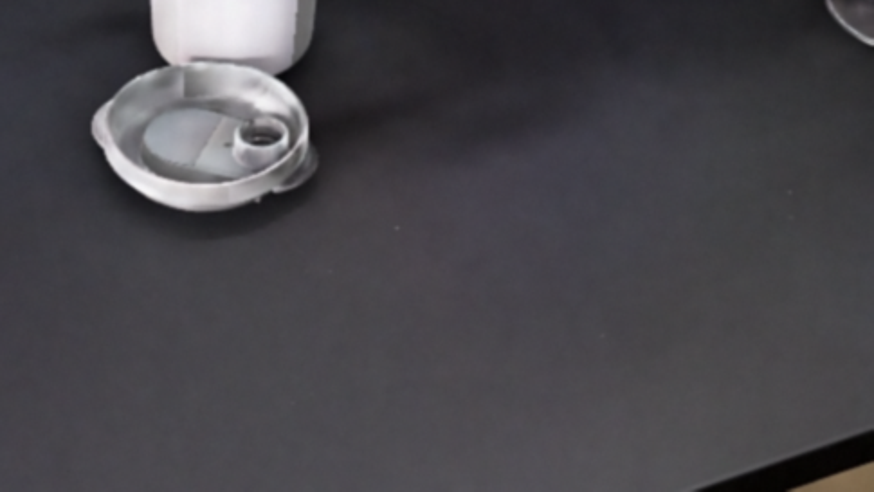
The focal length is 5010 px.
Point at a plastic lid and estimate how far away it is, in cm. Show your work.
Location: (177, 132)
Opposite edges: (108, 161), (304, 110)
Size in pixels = √((304 - 108)² + (161 - 110)²) = 203 px
Actual size ≈ 8.9 cm
Distance = focal length · actual size / size in pixels = 5010 · 8.9 / 203 = 219.7 cm
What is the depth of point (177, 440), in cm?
201.0
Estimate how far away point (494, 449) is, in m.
2.008
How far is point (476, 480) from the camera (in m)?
1.993
